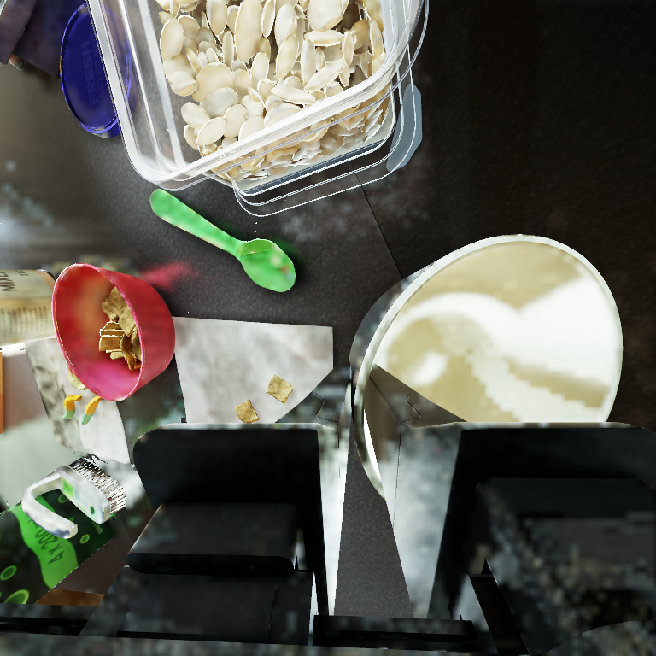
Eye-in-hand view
Checking: how far is the pink bowl at (111, 378) from my camera right now?
0.245 m.
I'd like to know which is nearer the camera: the point at (100, 136) or the green spoon at (268, 260).
The green spoon at (268, 260).
I want to know how far the pink bowl at (111, 378) is from the point at (519, 354).
0.339 m.
does the camera sit more than 0.3 m from the point at (448, 341)
Yes or no?
No.
need distance the green spoon at (268, 260) to the point at (448, 341)
0.137 m.
Next, the distance between the point at (196, 28) and the point at (100, 136).
0.163 m.
What's the as-the-crow-flies distance from the point at (157, 270) to the point at (220, 279)?
0.075 m.
